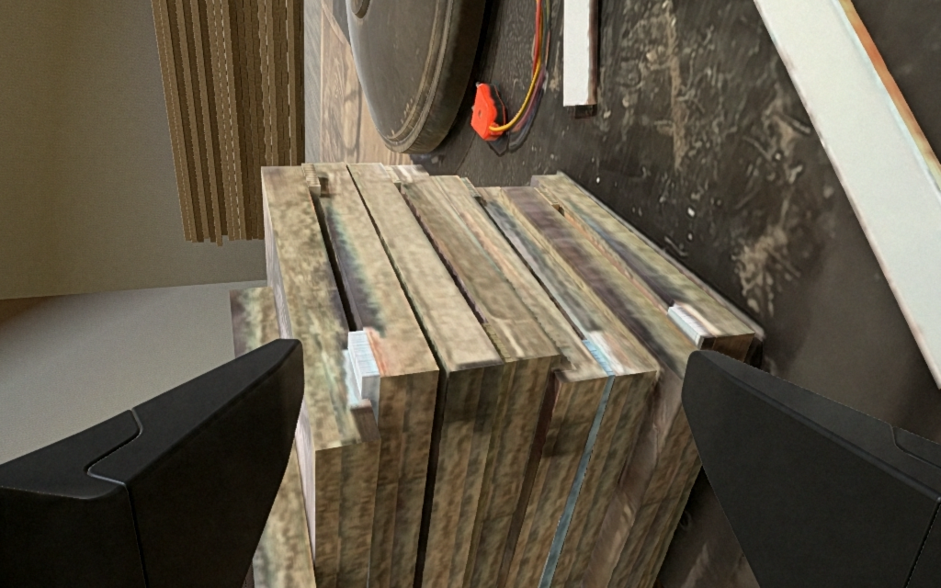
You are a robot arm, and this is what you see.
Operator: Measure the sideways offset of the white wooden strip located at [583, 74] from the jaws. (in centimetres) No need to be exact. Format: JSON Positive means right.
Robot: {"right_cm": 7}
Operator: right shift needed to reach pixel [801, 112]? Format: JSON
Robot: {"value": true}
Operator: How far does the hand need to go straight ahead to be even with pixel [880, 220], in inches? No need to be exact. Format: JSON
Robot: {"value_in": 4}
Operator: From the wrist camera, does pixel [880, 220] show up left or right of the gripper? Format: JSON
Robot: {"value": "right"}
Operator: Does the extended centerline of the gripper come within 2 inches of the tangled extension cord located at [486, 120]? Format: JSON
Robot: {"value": true}
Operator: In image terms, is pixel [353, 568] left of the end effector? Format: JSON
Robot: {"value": true}
